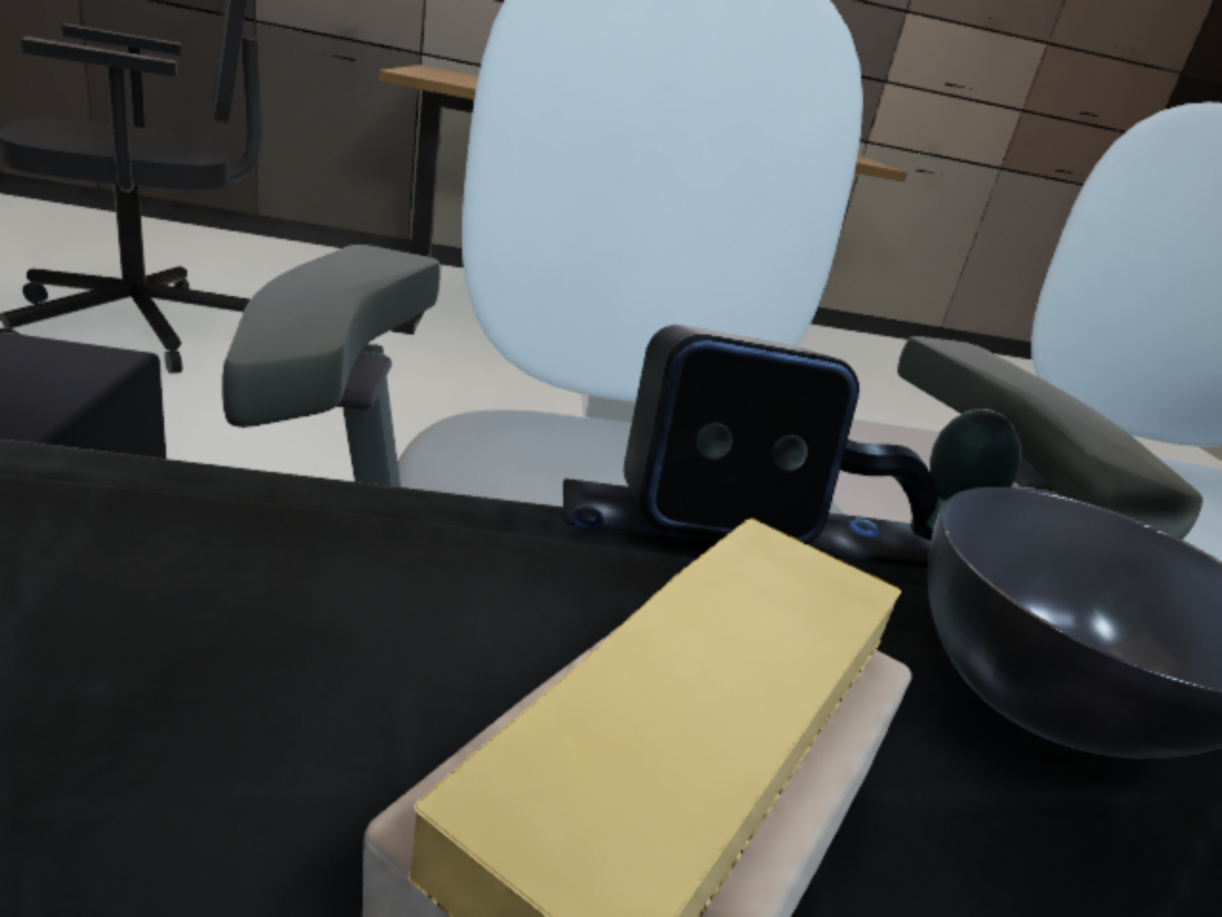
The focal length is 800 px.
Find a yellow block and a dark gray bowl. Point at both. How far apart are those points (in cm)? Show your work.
Yellow block: at (673, 728), depth ≈ 8.8 cm
Dark gray bowl: at (1144, 635), depth ≈ 16.6 cm
Difference across the image ≈ 10.4 cm
Depth difference = 16.6 - 8.8 = 7.8 cm
Distance = √(difference across the image² + depth difference²) = √(10.4² + 7.8²) = 13.0 cm
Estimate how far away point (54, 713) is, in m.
0.116
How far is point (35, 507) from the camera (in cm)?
15.8
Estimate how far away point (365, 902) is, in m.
0.087
